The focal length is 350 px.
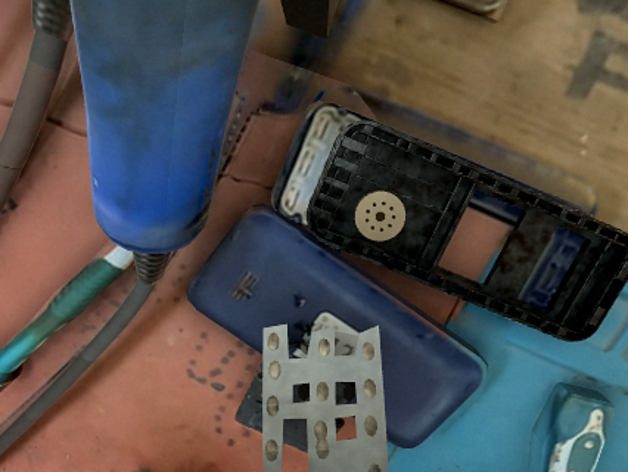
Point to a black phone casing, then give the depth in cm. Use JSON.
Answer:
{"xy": [379, 196], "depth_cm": 11.8}

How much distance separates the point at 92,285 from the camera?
129mm

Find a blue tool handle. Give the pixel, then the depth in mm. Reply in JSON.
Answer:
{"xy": [152, 0], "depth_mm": 47}

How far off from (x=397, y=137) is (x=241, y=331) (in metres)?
0.09

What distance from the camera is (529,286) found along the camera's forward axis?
132 millimetres

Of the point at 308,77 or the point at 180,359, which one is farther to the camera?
the point at 180,359

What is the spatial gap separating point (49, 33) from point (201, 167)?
0.242ft

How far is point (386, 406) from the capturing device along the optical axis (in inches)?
5.70

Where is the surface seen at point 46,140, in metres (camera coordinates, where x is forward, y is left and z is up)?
(0.128, 0.097, 0.035)

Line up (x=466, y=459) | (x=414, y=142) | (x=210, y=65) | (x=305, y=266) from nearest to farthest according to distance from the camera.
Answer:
(x=210, y=65) → (x=414, y=142) → (x=305, y=266) → (x=466, y=459)

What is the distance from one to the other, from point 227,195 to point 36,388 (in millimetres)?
117

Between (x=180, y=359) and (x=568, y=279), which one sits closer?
(x=568, y=279)

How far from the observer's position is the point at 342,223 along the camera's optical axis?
4.86 inches

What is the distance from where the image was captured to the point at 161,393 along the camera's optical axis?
0.15 metres

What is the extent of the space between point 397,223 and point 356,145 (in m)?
0.03

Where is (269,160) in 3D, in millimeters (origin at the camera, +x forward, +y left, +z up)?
(129, 16, 28)

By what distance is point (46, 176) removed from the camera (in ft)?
0.43

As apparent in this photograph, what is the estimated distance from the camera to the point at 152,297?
14.3 centimetres

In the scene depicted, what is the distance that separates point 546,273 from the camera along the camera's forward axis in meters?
0.13
